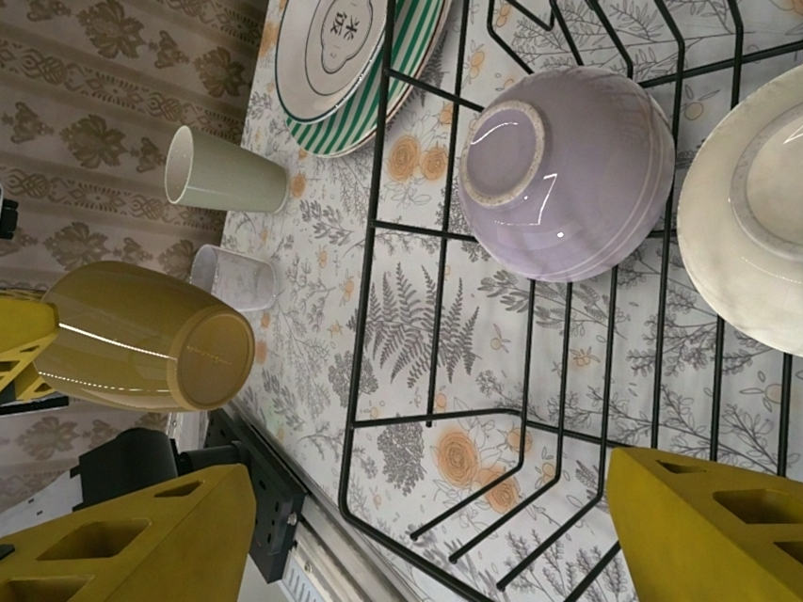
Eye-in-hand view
Prompt: vertical offset, wrist-cam image, gripper line to the light purple bowl @ 561,149
Measure in cm.
Response: up 3.9

Prompt: Suppose you drive the end effector forward by 20 cm. Would you still come up short of the mustard yellow cup @ 120,349? True or false?
Response: False

Prompt: To line the tool tip up with the black wire dish rack @ 354,520, do you move up or down in the image?
Response: down

Prompt: In which direction and by how much should the end effector translate sideways to align with the mustard yellow cup @ 120,349? Measure in cm.
Response: left 12.9

Prompt: How far should the hand move laterally to line up with the light purple bowl @ 561,149? Measure in cm.
Response: right 6.3

Prompt: What lateral offset do the fingertips have to make up to be aligned with the black wire dish rack @ 354,520? Measure in cm.
Response: left 3.4

